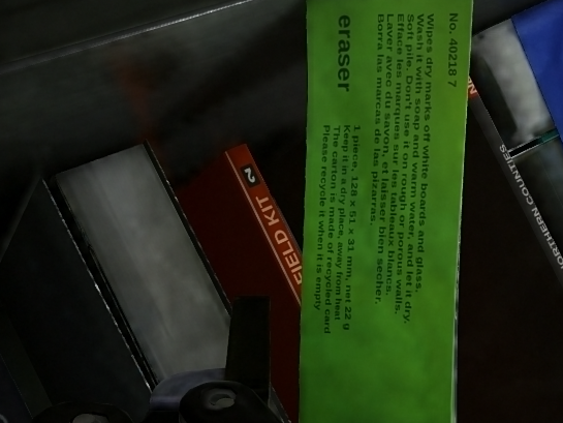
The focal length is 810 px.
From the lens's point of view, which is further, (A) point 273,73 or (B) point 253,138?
(B) point 253,138

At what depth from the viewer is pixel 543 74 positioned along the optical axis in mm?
322

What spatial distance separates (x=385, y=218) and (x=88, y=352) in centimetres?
12.2

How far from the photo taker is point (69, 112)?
177 mm

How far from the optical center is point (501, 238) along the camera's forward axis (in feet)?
1.03

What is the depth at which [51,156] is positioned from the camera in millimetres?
205

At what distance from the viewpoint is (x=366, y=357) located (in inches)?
6.88

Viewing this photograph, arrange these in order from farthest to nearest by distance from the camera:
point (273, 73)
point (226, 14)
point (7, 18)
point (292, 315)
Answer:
1. point (292, 315)
2. point (273, 73)
3. point (226, 14)
4. point (7, 18)

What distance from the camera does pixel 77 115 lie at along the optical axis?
0.18m

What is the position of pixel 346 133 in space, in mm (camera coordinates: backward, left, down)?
(-174, -14, -17)

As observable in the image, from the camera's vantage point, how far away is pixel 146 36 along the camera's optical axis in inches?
6.09

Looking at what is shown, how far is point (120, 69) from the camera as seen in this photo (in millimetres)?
166

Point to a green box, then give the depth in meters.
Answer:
(378, 167), 0.173 meters

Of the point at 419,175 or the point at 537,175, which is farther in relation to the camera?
the point at 537,175

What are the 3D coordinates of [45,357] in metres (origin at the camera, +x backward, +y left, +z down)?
(-0.316, 0.092, 0.057)

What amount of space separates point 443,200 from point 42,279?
148mm

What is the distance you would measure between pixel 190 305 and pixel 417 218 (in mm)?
81

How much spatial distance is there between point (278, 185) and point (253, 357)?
0.937ft
